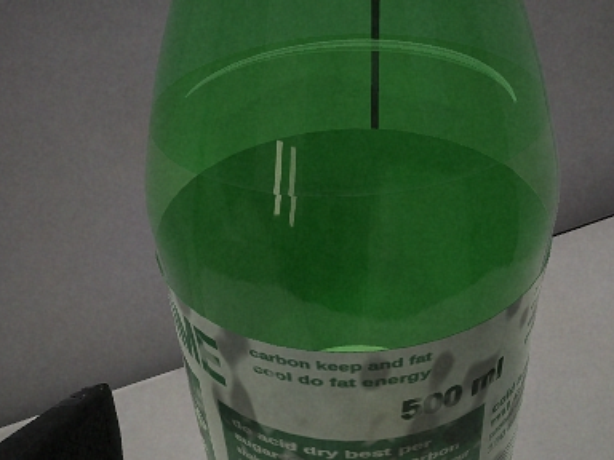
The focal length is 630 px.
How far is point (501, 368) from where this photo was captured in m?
0.09

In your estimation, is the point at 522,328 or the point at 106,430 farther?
the point at 106,430

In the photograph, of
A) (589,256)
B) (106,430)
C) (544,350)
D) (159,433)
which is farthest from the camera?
(589,256)

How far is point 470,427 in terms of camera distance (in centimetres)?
9.0

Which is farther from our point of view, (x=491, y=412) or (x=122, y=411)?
(x=122, y=411)

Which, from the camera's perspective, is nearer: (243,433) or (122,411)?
(243,433)

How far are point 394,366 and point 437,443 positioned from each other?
1.9cm

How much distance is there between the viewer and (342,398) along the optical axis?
80mm

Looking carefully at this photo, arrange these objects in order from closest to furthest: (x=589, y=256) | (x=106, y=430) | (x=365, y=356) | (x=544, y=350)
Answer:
1. (x=365, y=356)
2. (x=106, y=430)
3. (x=544, y=350)
4. (x=589, y=256)

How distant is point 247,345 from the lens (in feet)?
0.26

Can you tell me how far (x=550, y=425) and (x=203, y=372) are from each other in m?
0.20

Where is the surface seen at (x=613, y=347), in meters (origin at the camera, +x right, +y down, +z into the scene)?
(0.141, 0.054, 0.285)

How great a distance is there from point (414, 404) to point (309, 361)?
16 mm

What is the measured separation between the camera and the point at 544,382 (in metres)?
0.27

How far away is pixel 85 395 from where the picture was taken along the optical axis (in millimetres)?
115

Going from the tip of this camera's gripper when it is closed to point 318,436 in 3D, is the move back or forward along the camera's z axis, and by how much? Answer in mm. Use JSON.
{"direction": "back", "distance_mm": 35}

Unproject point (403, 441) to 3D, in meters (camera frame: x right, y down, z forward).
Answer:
(0.013, 0.029, 0.086)

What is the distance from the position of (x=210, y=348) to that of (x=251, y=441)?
0.02 m

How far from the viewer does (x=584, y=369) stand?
0.28 m

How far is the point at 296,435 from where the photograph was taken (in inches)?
3.41

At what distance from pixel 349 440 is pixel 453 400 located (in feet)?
0.05

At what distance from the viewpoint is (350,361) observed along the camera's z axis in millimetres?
76

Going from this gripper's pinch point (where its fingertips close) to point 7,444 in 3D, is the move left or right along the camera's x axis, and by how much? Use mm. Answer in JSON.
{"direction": "left", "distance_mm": 58}

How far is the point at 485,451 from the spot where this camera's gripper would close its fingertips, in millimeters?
29

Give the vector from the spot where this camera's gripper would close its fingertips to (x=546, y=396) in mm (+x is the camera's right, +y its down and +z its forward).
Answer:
(90, 34, 144)

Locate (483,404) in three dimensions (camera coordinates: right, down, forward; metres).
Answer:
(0.025, 0.025, 0.089)
